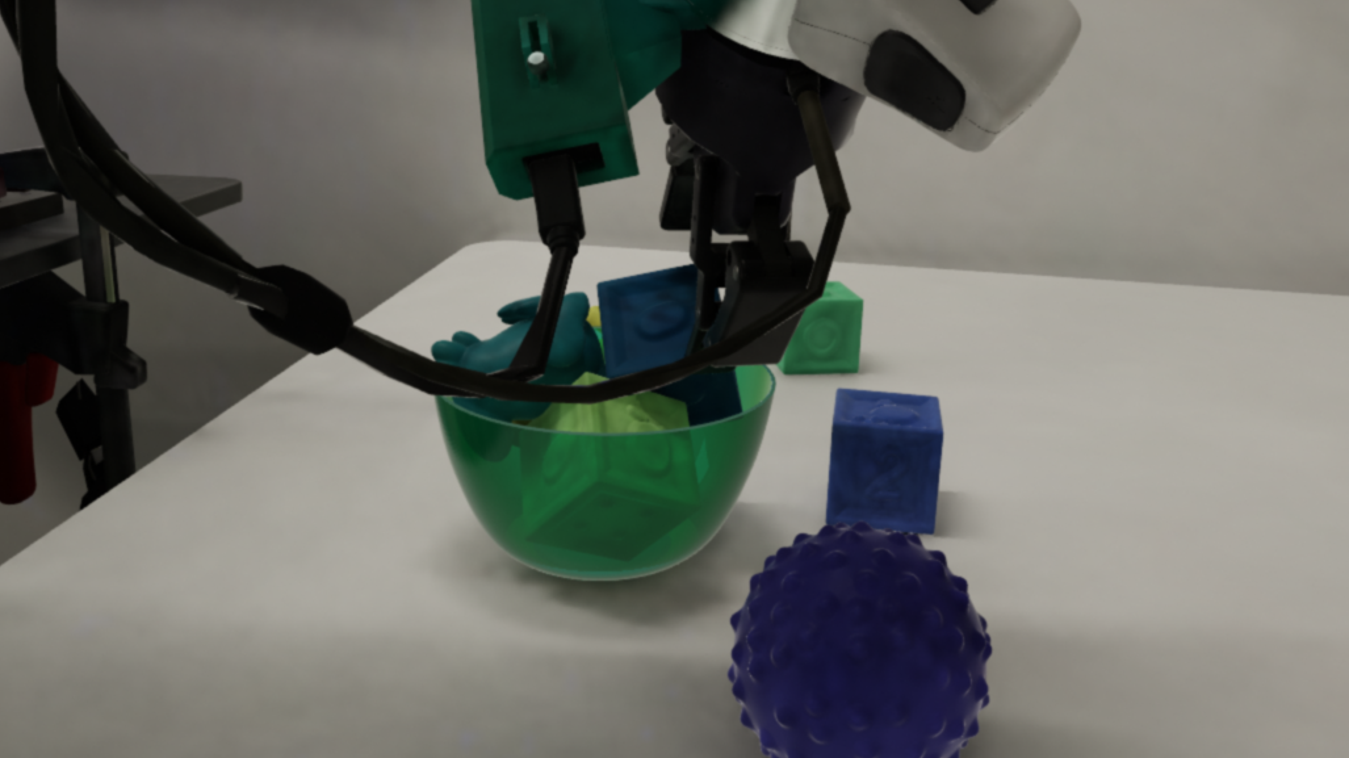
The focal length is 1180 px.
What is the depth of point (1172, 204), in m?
1.148
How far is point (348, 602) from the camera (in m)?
0.482
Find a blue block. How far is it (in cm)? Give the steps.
Pixel: (872, 434)
Opposite edges: (830, 456), (940, 466)
Size in the image = √((940 - 830)² + (466 - 456)²) = 110 px
Real size ≈ 5.3 cm
Distance from the camera = focal length · real size / size in the image = 1180 · 5.3 / 110 = 56.9 cm
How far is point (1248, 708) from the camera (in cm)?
44.4
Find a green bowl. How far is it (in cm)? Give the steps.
Pixel: (671, 511)
Opposite edges: (463, 494), (753, 465)
Size in the image = √((753 - 463)² + (494 - 465)²) = 291 px
Real size ≈ 12.1 cm
Distance from the camera = focal length · real size / size in the image = 1180 · 12.1 / 291 = 49.1 cm
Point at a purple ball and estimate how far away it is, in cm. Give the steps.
Pixel: (883, 708)
Opposite edges: (731, 655), (986, 668)
Size in the image = √((986 - 731)² + (668 - 655)²) = 255 px
Real size ≈ 7.9 cm
Distance from the camera = focal length · real size / size in the image = 1180 · 7.9 / 255 = 36.6 cm
